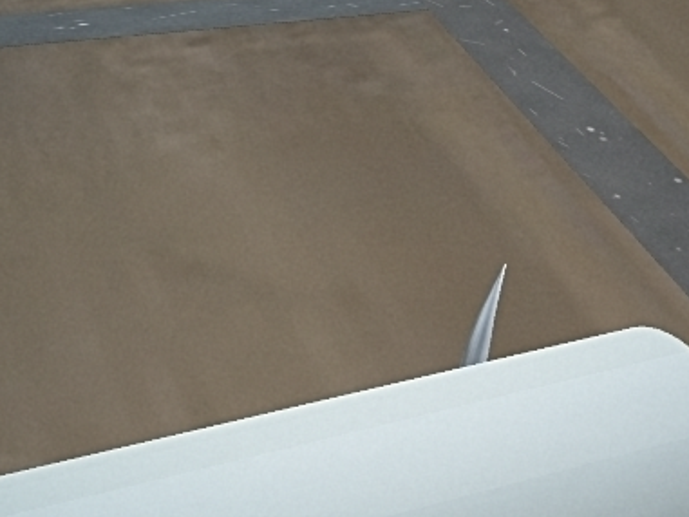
**Question:** Which lies at the greater depth: the spot at (532, 248) or the spot at (230, 111)?
**Answer:** As for the spot at (532, 248) and the spot at (230, 111), the farther away is the spot at (230, 111).

**Question:** Between the spot at (82, 165) and the spot at (22, 344), which is at greater depth?
**Answer:** Between the spot at (82, 165) and the spot at (22, 344), the object deeper in the scene is the spot at (82, 165).

**Question:** Next, the distance between the spot at (40, 297) and the spot at (230, 111).
**Answer:** The distance from the spot at (40, 297) to the spot at (230, 111) is 0.092 m.

**Question:** Depth reading at the spot at (11, 226)?
**Answer:** In camera coordinates, the spot at (11, 226) has a depth of 0.410 m.

**Question:** What distance separates the spot at (22, 344) from the spot at (11, 226)?
**Answer:** The 3D distance between the spot at (22, 344) and the spot at (11, 226) comes to 0.048 m.

**Question:** So how far away from us is the spot at (454, 266) in this picture?
**Answer:** The depth of the spot at (454, 266) is 0.393 m.

**Question:** I need the actual distance from the spot at (82, 165) to the spot at (532, 248), not the on-screen one.
**Answer:** The direct distance between the spot at (82, 165) and the spot at (532, 248) works out to 0.100 m.

**Question:** depth from camera for the spot at (40, 297)
**Answer:** The spot at (40, 297) lies at roughly 0.384 m from the camera.

